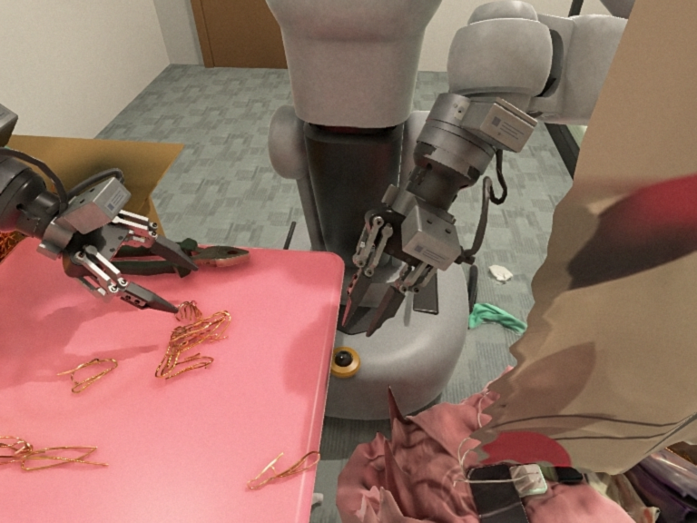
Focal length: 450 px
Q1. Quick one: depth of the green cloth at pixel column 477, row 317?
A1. 1360 mm

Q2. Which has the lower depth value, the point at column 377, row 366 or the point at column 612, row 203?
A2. the point at column 612, row 203

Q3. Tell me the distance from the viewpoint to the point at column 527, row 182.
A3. 1917 mm

